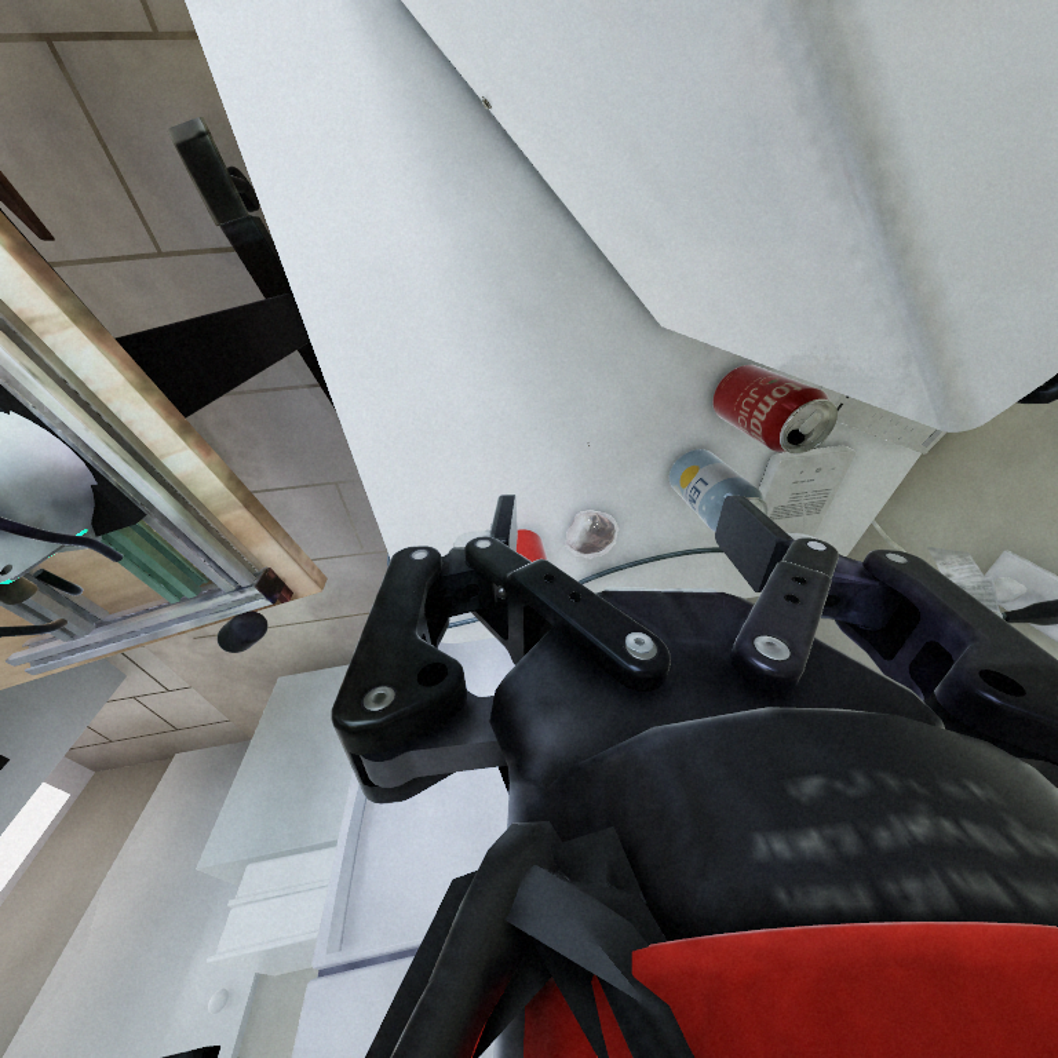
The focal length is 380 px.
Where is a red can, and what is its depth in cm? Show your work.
Pixel: (770, 404)
Endpoints: (716, 389), (830, 432)
Size in pixels = sqrt((830 - 716)^2 + (432 - 389)^2) = 122 px
Physical size ≈ 12.4 cm
Distance = focal length * physical size / size in pixels = 380 * 12.4 / 122 = 38.6 cm
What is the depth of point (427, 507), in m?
0.495
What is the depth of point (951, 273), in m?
0.114
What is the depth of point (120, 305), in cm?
90.7
